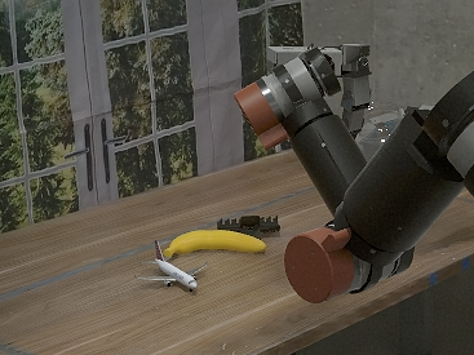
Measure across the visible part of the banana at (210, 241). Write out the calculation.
Physical size ≈ 14.9 cm
Opposite edges: (170, 244), (259, 239)
Apparent size = √((259 − 170)² + (244 − 239)²) = 89 px
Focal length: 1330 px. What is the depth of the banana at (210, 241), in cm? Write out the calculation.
Distance = focal length × physical size / apparent size = 1330 × 14.9 / 89 = 222.7 cm
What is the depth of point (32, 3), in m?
2.351
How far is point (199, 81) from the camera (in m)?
2.746
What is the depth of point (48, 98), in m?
2.418
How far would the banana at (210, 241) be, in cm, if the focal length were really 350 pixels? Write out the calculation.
Distance = focal length × physical size / apparent size = 350 × 14.9 / 89 = 58.6 cm
